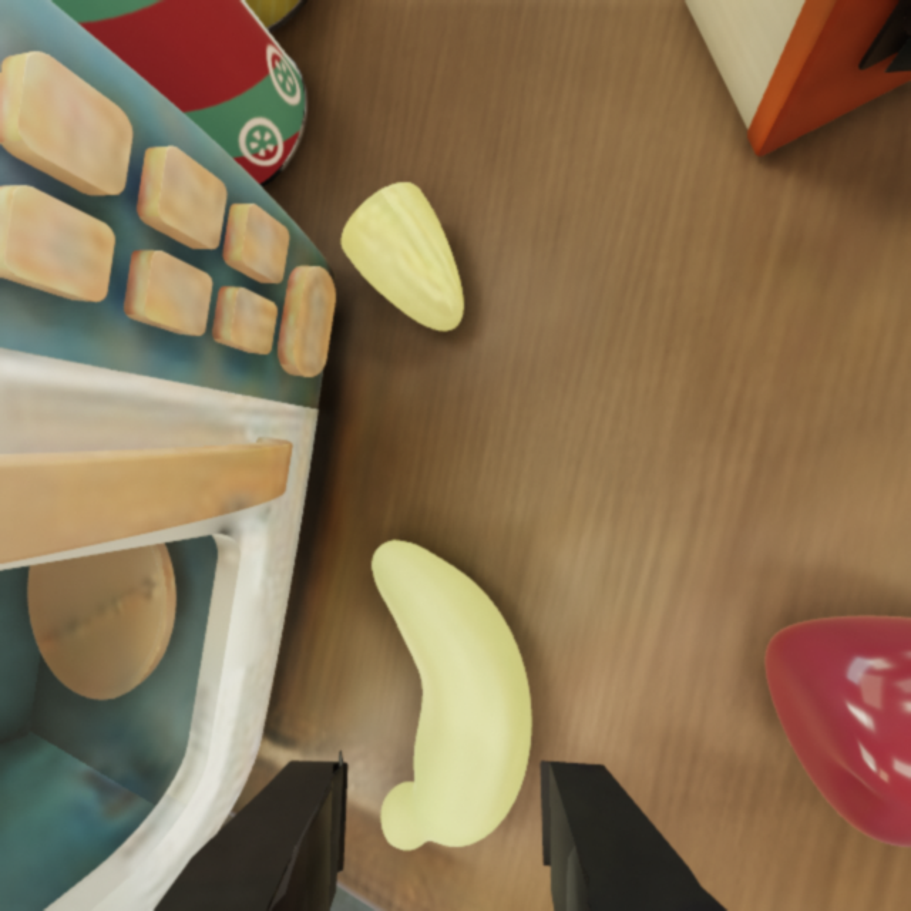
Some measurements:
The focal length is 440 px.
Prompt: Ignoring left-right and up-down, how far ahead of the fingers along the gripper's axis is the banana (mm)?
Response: Approximately 30 mm

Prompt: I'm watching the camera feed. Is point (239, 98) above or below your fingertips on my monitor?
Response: Above

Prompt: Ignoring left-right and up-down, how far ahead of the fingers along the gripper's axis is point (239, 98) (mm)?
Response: Approximately 58 mm

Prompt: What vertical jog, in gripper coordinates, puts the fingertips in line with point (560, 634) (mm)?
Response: Up 12 mm

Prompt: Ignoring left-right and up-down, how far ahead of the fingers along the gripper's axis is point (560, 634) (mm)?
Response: Approximately 50 mm

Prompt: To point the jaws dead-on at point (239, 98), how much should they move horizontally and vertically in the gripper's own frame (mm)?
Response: Left 69 mm; up 187 mm

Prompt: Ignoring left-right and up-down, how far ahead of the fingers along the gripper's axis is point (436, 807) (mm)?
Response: Approximately 32 mm

